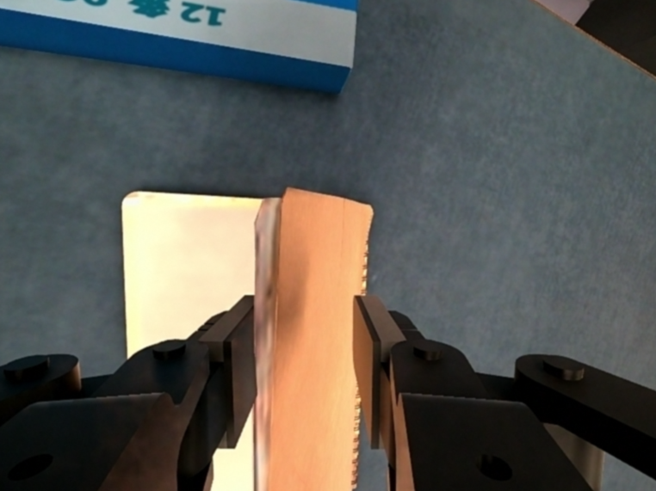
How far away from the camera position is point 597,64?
0.256m

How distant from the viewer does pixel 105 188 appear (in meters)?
0.189

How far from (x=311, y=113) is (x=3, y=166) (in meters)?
0.174

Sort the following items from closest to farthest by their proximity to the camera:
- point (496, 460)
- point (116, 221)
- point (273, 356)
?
point (496, 460)
point (273, 356)
point (116, 221)

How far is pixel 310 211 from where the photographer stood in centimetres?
10.9

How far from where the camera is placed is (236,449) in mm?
217

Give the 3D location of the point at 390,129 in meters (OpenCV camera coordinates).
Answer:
(0.043, -0.080, 0.224)

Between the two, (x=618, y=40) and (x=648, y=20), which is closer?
(x=648, y=20)

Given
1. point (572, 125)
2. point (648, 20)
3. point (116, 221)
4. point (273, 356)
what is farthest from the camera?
point (648, 20)

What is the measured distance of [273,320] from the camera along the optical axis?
89mm

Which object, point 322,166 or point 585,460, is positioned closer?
point 585,460

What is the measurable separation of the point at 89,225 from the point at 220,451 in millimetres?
164

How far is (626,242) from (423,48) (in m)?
0.243

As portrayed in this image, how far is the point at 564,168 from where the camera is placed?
26.0 centimetres

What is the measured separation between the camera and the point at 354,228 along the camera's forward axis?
0.611 ft

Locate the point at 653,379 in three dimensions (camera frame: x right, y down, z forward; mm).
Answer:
(312, 129, 312)

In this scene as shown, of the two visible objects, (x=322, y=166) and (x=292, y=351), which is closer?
(x=292, y=351)

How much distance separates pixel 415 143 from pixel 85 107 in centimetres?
20.2

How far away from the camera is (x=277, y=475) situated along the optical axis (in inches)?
3.79

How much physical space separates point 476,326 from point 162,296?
9.00 inches

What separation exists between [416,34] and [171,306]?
23.7 cm

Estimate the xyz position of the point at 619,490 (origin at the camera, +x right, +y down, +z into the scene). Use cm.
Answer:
(28.6, 24.1, 32.0)

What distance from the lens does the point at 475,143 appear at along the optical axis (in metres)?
0.240
